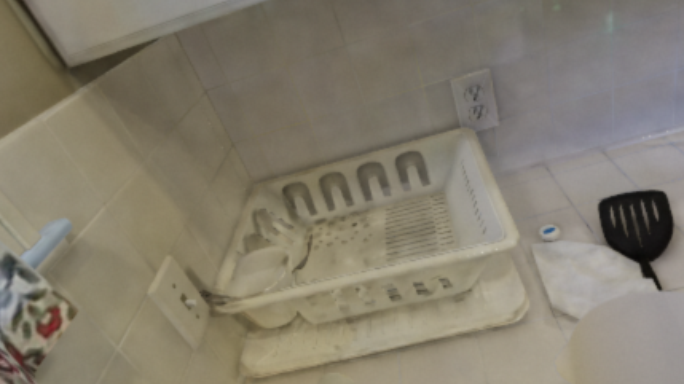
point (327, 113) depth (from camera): 87 cm
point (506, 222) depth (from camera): 60 cm
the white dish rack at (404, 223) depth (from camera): 84 cm
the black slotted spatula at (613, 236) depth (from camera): 65 cm
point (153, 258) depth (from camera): 59 cm
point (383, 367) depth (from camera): 64 cm
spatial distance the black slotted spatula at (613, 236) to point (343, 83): 51 cm
